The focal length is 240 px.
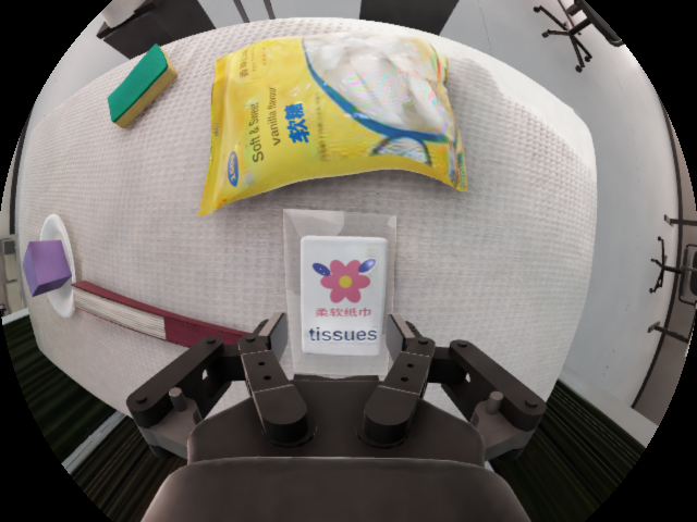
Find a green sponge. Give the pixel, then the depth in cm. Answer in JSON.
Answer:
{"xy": [149, 78], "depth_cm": 14.8}

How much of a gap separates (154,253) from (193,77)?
204mm

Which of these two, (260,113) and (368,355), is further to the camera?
(368,355)

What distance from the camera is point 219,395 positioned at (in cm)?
8.7

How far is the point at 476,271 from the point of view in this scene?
0.216 meters

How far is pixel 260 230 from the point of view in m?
0.202

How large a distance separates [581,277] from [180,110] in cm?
54.5

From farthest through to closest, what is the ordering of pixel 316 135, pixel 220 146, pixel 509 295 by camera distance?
pixel 509 295 > pixel 220 146 > pixel 316 135

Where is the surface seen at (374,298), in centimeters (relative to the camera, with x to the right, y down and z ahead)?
(2.1, 3.1, 19.6)

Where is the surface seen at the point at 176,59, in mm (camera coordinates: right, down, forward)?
(-212, -249, 169)

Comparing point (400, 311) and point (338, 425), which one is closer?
point (338, 425)

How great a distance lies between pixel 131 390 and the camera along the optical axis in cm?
22.9

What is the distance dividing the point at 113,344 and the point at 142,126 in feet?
0.981

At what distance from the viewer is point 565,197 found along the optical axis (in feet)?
0.694

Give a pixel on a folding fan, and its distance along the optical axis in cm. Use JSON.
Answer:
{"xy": [146, 315], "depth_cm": 19.7}

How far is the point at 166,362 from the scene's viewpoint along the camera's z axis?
0.223 m

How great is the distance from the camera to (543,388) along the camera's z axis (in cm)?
25.3

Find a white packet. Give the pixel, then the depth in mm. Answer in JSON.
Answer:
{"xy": [339, 294], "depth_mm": 194}

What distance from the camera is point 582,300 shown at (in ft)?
0.767

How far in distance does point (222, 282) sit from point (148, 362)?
0.183 meters
